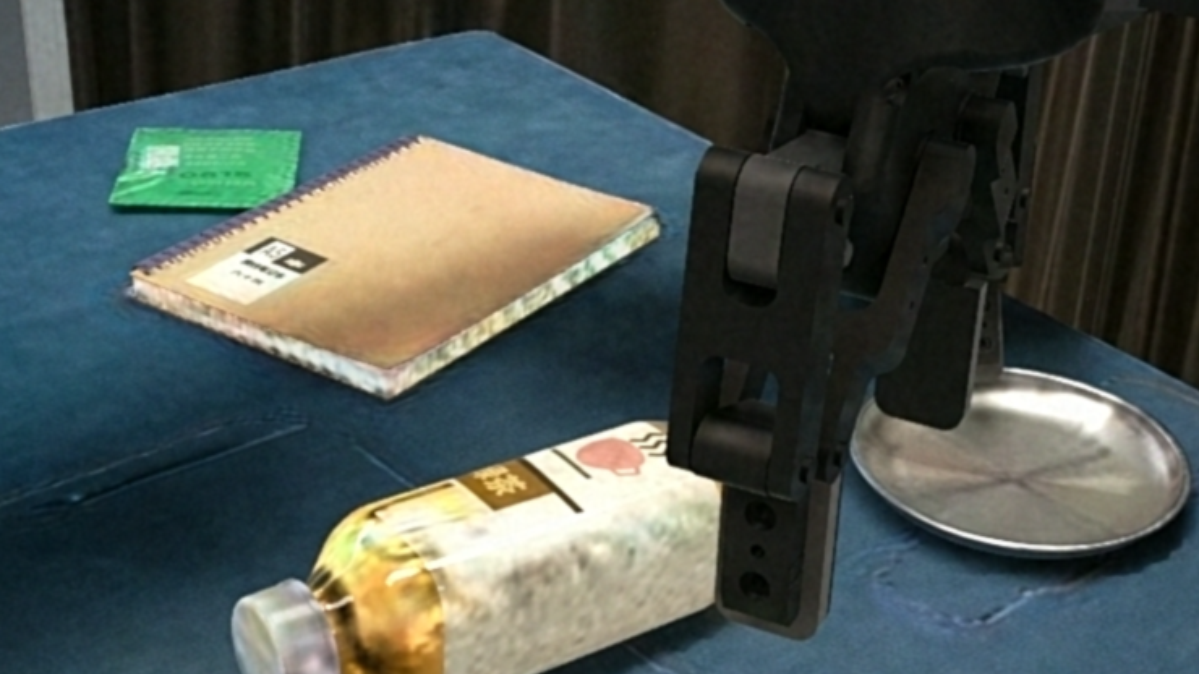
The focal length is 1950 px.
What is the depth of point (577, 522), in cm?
63.8
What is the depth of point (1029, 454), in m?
0.808
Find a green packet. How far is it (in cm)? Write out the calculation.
Position in the image: (240, 174)
Opposite edges: (121, 166), (296, 169)
Apparent size = √((296 - 121)² + (169 - 166)²) = 175 px
Real size ≈ 8.4 cm
Depth = focal length × real size / apparent size = 1950 × 8.4 / 175 = 93.6 cm
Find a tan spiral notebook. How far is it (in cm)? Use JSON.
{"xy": [460, 234], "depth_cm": 91.5}
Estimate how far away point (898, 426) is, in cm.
81.3
